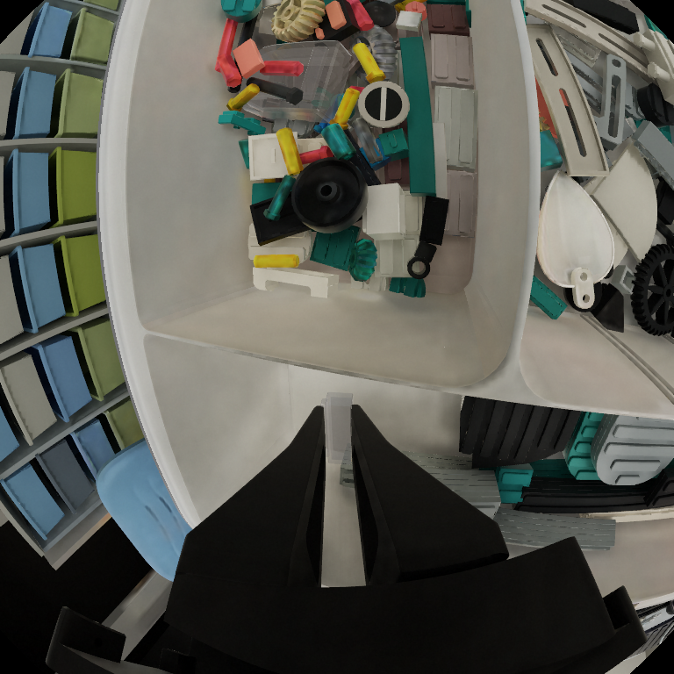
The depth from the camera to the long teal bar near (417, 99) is 78 mm.
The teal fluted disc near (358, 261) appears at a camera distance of 101 mm.
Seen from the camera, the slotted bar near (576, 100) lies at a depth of 58 mm.
